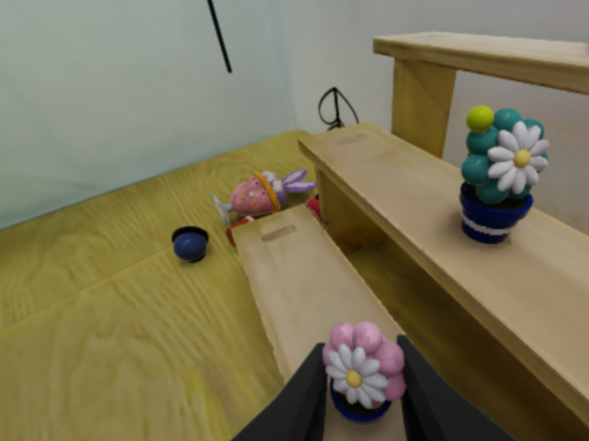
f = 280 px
depth of the pink cup seen at (255, 192)
(in mm)

295 millimetres

Say which is more distant from the camera: point (421, 361) or point (426, 130).

Point (426, 130)

how much farther is point (361, 248) compared to point (437, 232)
(in mm)

146 millimetres

